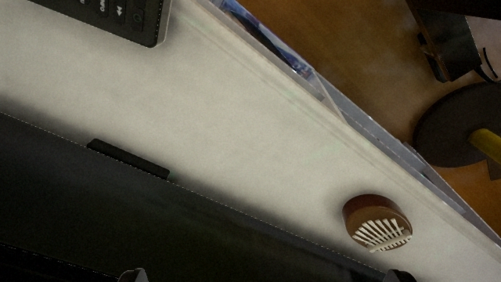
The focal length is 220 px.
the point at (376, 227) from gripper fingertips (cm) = 13.8
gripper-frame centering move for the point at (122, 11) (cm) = left: 6.6, up: 9.2
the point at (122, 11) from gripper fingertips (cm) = 12.7
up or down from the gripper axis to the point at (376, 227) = down
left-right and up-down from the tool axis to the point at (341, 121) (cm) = right: 6.3, up: 2.2
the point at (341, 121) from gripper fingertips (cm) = 11.5
